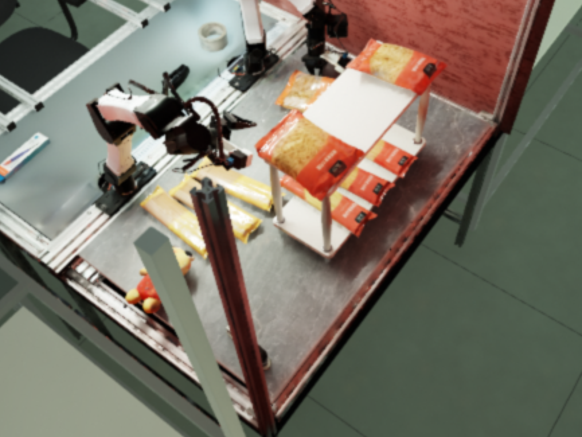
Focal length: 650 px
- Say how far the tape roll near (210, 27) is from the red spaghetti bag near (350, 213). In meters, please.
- 0.96 m.
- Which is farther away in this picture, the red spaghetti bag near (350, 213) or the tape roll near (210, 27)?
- The tape roll.
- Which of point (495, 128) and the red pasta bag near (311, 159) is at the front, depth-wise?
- The red pasta bag near (311, 159).
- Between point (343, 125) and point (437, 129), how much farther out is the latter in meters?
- 0.44 m.
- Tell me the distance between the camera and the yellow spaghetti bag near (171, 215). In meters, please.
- 1.86 m.
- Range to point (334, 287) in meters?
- 1.73 m.
